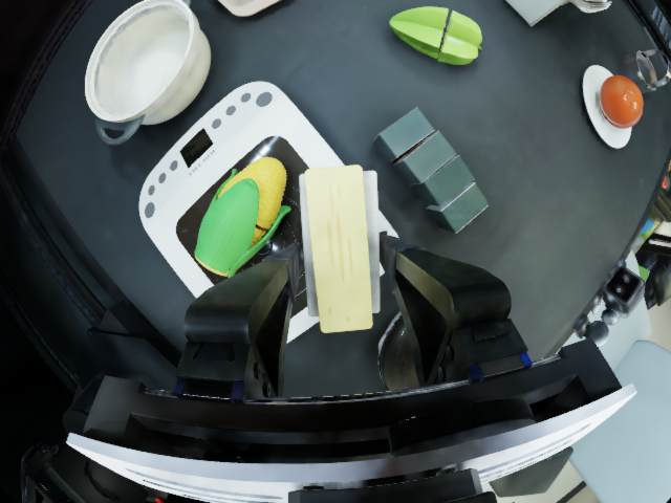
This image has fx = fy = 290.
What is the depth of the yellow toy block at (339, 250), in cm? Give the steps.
Real size: about 7.5 cm
Opposite edges: (333, 166), (346, 330)
Size in pixels = sqrt((346 - 333)^2 + (330 - 166)^2) = 165 px
Distance = focal length * real size / size in pixels = 290 * 7.5 / 165 = 13.2 cm
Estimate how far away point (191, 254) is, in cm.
20.3
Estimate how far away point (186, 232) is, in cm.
20.0
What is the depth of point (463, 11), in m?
0.192
